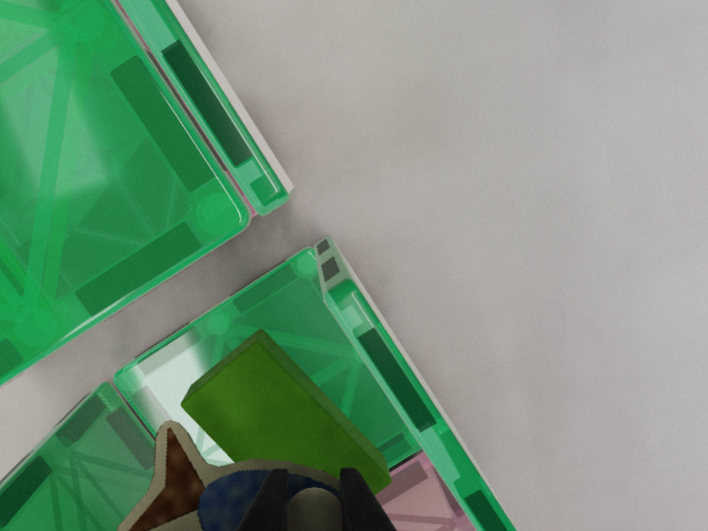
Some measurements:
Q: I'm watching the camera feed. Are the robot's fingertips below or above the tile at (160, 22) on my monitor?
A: below
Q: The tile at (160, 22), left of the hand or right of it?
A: left
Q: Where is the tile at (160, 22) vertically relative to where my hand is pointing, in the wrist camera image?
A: 8.2 cm up
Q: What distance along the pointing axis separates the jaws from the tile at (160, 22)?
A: 1.3 cm
